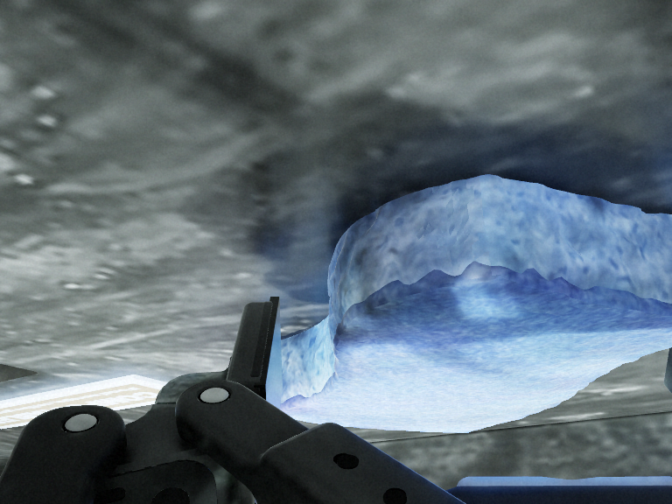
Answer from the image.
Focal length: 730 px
Could you estimate how far point 259,5 is from the camera in metres? Digits only.
Answer:
0.081
From the camera's viewpoint, is the blue sponge at 495,283 closer in than point 314,3?
Answer:
no
How far from the camera would you say point 88,49 is in metres? Digits only.
Answer:
0.088
